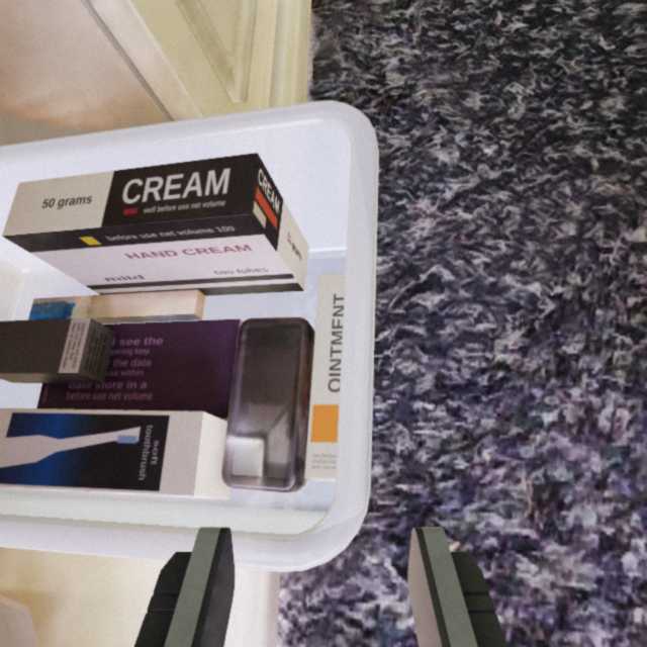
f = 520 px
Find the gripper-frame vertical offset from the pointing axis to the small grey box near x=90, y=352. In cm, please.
5.2cm down
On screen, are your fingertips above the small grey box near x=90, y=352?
no
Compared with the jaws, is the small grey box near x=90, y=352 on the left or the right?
left
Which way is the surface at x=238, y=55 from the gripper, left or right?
left
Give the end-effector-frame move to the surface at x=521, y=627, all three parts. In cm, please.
12.2cm right, 19.9cm down, 12.3cm forward
